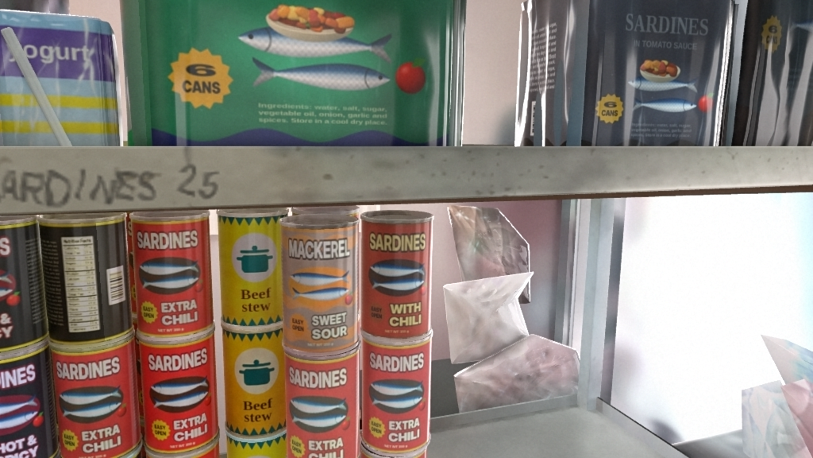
point-to-point distance the red sardine can seen at x=88, y=400–the black sardine can seen at x=95, y=268:
9 cm
true width of the grey orange fish can seen at x=333, y=328:
5 cm
the grey orange fish can seen at x=333, y=328 max extent:
10 cm
